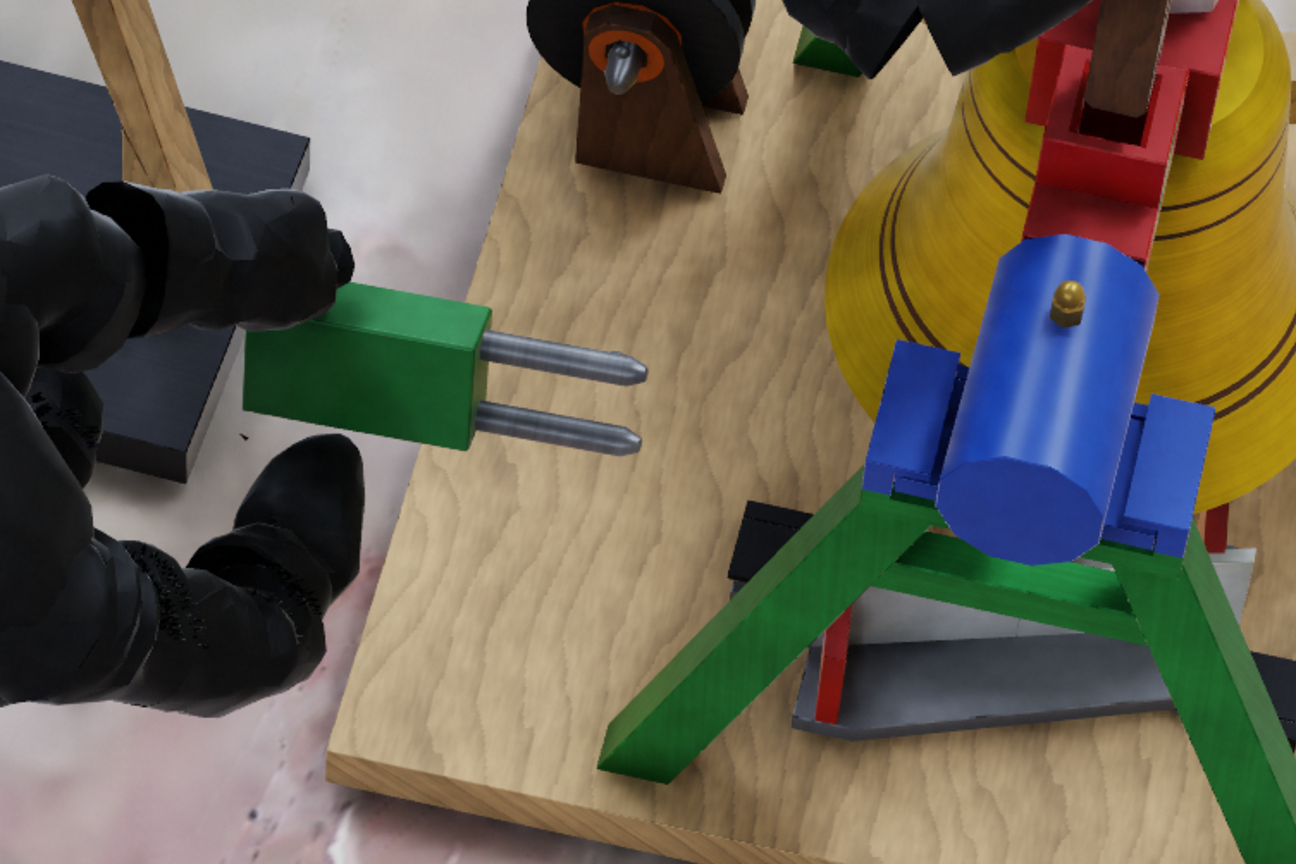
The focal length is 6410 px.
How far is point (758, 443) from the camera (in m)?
1.155
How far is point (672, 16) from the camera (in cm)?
115.9
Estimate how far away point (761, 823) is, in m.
1.107
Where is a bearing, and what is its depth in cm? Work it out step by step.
Location: (1016, 432)
Opposite edges: (1024, 564), (1028, 239)
Size in pixels = √((1028 - 1024)² + (564 - 239)²) = 325 px
Actual size ≈ 5.2 cm
Distance = focal length · actual size / size in pixels = 6410 · 5.2 / 325 = 102.6 cm
